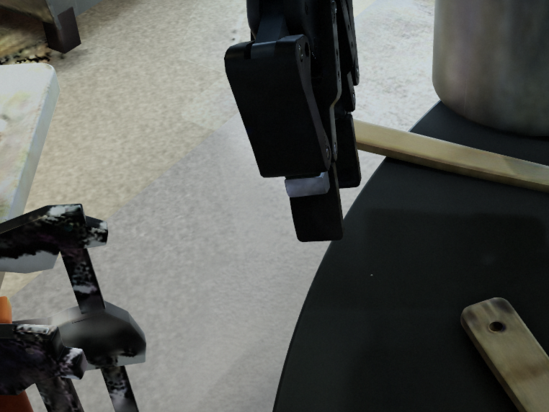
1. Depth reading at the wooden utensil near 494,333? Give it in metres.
0.40
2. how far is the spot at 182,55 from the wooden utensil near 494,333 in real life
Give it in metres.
1.79
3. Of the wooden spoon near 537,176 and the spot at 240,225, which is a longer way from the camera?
spot at 240,225
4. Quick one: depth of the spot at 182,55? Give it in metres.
2.11
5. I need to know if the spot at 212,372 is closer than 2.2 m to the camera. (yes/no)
yes
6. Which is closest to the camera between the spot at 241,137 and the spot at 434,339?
spot at 434,339
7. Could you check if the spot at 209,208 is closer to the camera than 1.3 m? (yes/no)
no
